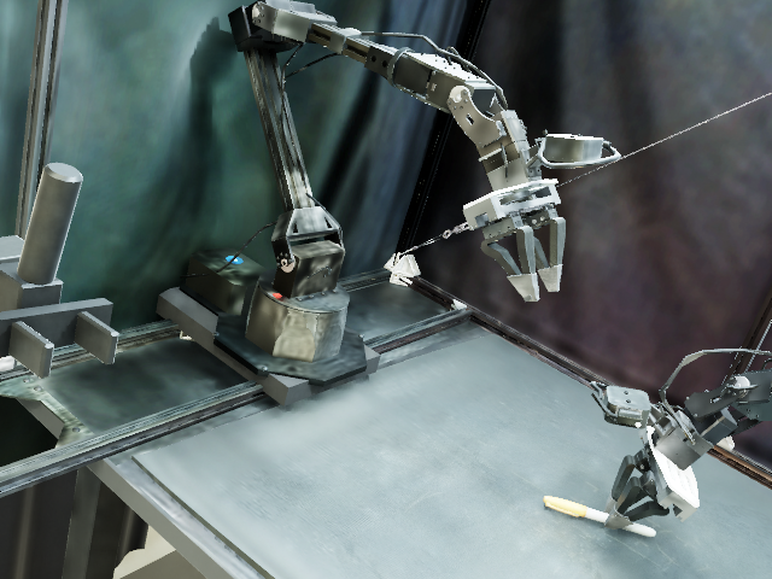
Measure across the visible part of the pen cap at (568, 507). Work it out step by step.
True size ≈ 5.2 cm
Opposite edges: (543, 500), (585, 512)
Size in the image = √((585 - 543)² + (512 - 500)²) = 44 px
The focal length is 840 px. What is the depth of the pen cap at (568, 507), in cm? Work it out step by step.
Distance from the camera = focal length × true size / size in the image = 840 × 5.2 / 44 = 99.3 cm
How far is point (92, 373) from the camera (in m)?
1.02
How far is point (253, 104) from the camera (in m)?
1.21
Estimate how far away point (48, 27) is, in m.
0.81
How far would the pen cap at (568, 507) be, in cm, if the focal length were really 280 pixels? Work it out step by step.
Distance from the camera = focal length × true size / size in the image = 280 × 5.2 / 44 = 33.1 cm
